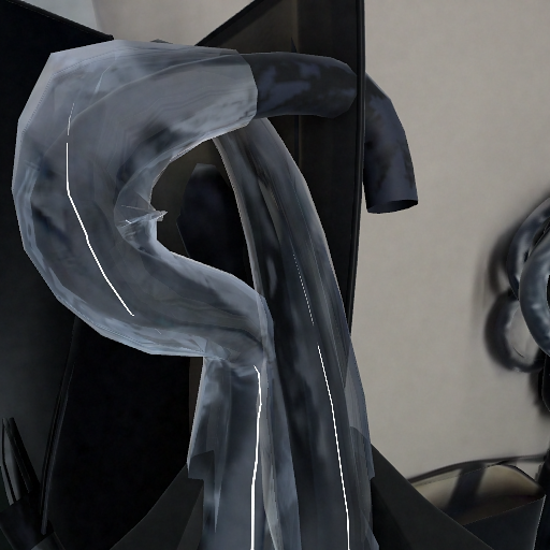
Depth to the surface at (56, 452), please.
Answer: 13.6 cm.
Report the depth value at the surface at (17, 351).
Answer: 17.4 cm.
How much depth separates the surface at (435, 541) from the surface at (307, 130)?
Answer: 4.3 cm.
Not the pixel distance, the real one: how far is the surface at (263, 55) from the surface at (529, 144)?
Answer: 35.5 cm.
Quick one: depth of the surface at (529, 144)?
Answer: 35.7 cm.
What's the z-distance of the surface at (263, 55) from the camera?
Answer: 8.1 cm.
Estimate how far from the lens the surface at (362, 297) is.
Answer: 37.4 cm.
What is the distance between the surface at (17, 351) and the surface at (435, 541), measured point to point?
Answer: 17.0 cm.
